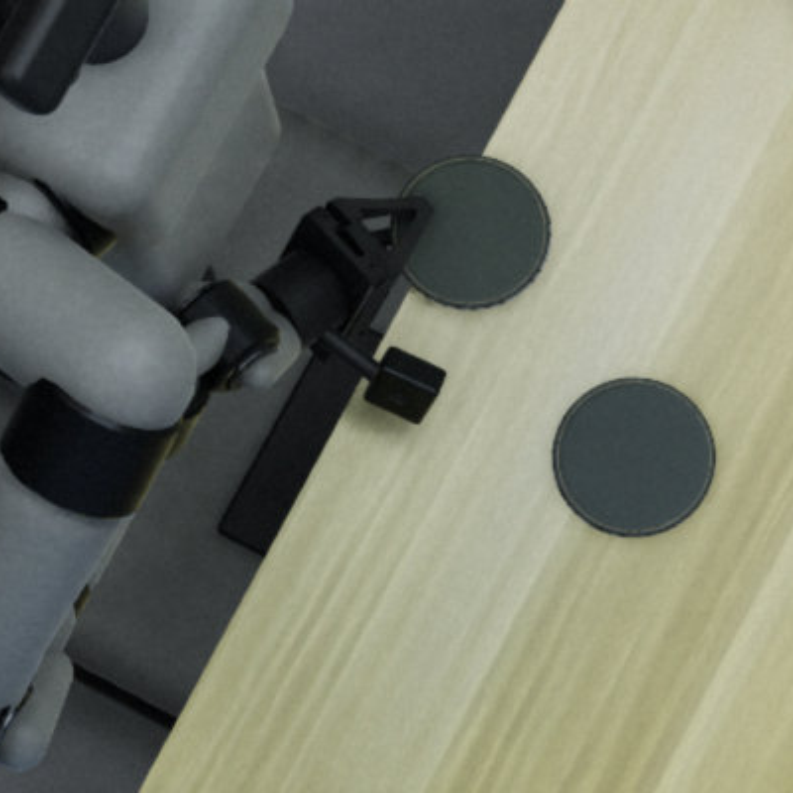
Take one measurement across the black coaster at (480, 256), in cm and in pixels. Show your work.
Actual size ≈ 10.6 cm
Opposite edges: (472, 154), (479, 308)
Size in the image = √((479 − 472)² + (308 − 154)²) = 154 px
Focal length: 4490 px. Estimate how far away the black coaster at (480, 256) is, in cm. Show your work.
Depth = focal length × actual size / size in the image = 4490 × 10.6 / 154 = 309.1 cm
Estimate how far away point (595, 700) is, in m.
2.90
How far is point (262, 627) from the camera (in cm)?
293.0
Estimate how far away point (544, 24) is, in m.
3.78
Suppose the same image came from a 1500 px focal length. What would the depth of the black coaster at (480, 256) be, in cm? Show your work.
Depth = focal length × actual size / size in the image = 1500 × 10.6 / 154 = 103.2 cm
